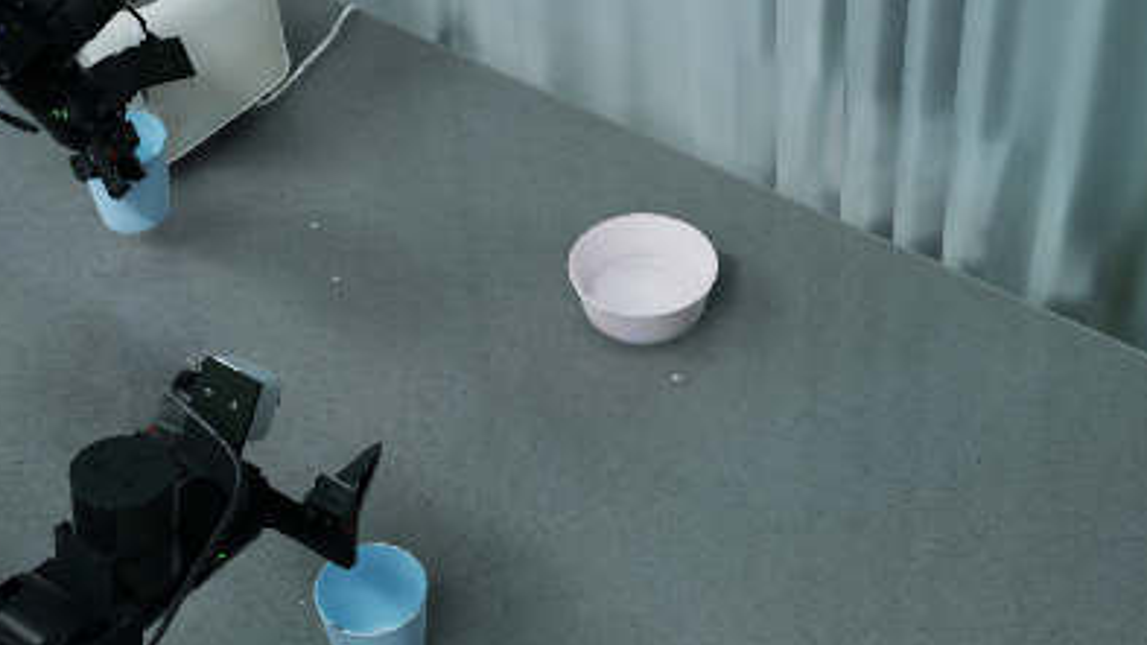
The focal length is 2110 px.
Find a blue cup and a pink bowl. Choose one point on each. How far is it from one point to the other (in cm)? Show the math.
Blue cup: pixel (380, 623), depth ≈ 153.0 cm
Pink bowl: pixel (669, 278), depth ≈ 178.7 cm
Gap in the image plane ≈ 33.2 cm
Depth gap = 178.7 - 153.0 = 25.7 cm
Total distance = sqrt(gap in the image plane^2 + depth gap^2) = sqrt(33.2^2 + 25.7^2) = 42.0 cm
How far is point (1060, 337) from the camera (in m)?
1.709
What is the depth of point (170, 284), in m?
1.835
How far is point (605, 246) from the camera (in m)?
1.791
